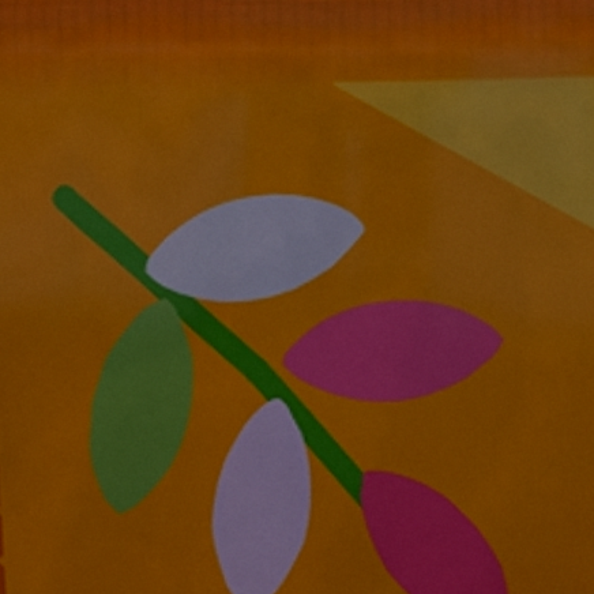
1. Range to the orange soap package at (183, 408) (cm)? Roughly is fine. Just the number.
10
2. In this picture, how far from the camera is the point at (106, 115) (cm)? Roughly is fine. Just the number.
10
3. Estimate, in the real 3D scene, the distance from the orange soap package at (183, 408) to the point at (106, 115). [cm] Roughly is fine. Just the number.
2
